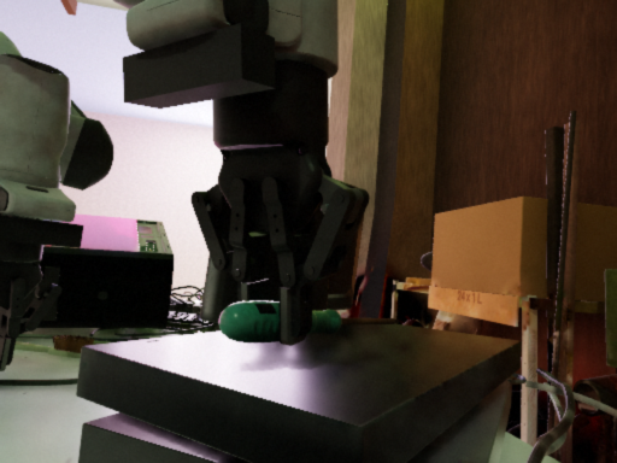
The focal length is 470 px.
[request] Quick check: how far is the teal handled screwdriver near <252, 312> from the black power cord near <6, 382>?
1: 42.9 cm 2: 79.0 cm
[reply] 1
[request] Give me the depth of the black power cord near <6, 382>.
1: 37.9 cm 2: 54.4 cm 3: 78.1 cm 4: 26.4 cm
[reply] 2
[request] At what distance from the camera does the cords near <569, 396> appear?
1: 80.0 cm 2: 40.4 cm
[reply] 2
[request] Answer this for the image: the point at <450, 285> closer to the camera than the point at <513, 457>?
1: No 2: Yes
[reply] 1
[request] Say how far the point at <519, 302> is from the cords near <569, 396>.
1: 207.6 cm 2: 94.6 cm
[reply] 2
